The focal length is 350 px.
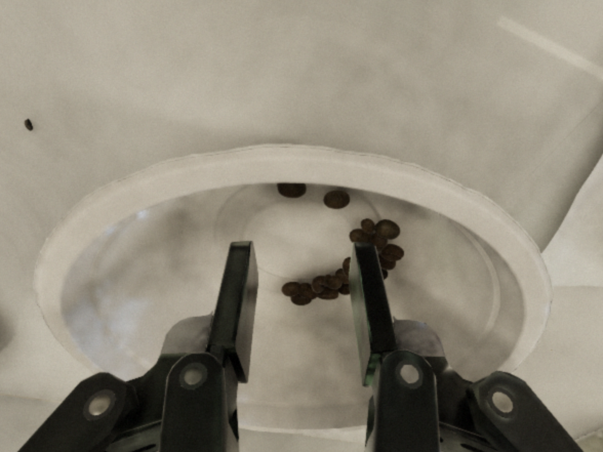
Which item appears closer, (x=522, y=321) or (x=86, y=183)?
(x=522, y=321)

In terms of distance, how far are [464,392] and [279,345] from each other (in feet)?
0.379

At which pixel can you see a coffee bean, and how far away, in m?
(337, 196), 0.131 m

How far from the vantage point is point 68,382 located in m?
0.261

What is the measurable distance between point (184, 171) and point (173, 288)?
0.102m

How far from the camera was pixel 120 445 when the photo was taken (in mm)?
74

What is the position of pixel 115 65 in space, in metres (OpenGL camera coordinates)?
(-0.057, 0.049, -0.107)

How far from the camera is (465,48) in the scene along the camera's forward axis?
0.101 m

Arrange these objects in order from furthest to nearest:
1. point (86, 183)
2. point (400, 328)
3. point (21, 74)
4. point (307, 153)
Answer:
point (86, 183)
point (21, 74)
point (400, 328)
point (307, 153)

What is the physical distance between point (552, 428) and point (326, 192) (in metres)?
0.096

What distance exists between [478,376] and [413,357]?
69 millimetres

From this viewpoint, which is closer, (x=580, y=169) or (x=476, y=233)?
(x=476, y=233)

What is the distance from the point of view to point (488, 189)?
13.4cm

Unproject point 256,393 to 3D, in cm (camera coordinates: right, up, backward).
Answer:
(-2.1, -8.0, -16.7)

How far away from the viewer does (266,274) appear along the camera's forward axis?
170 mm

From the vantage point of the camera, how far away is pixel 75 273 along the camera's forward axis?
3.63 inches

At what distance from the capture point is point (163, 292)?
0.149 m

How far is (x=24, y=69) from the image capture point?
0.356 feet
